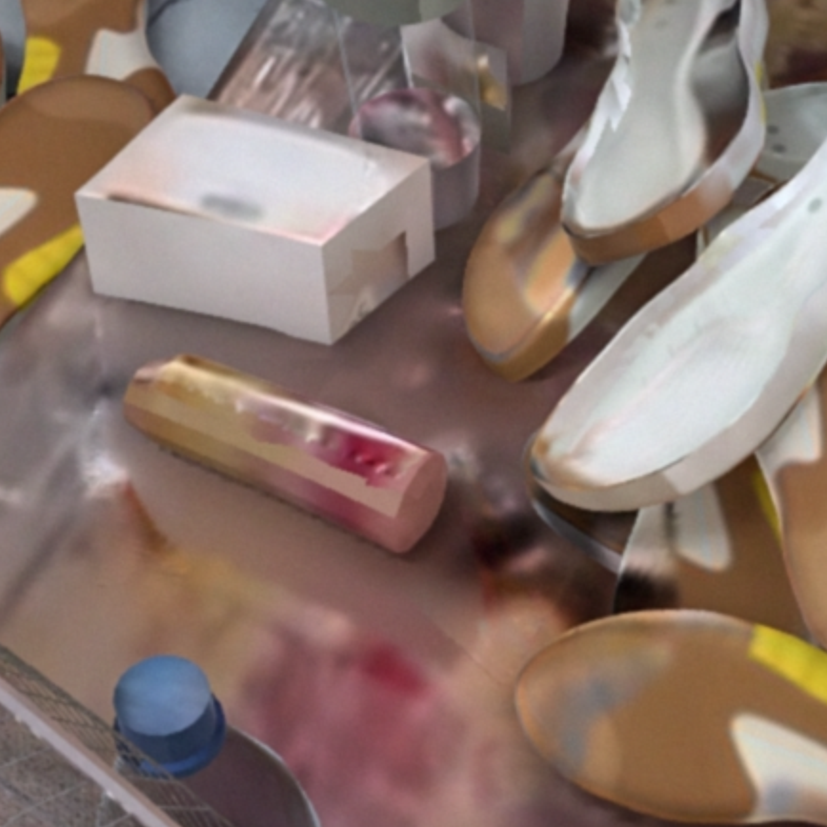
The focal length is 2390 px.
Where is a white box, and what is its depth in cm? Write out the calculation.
Pixel: (345, 202)
Edges: (88, 181), (434, 259)
Apparent size = √((434 - 88)² + (259 - 181)²) = 355 px
Actual size ≈ 18.7 cm
Distance from the camera = focal length · actual size / apparent size = 2390 · 18.7 / 355 = 125.9 cm
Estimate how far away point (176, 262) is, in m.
1.244
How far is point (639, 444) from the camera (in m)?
1.087
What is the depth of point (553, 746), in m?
1.079
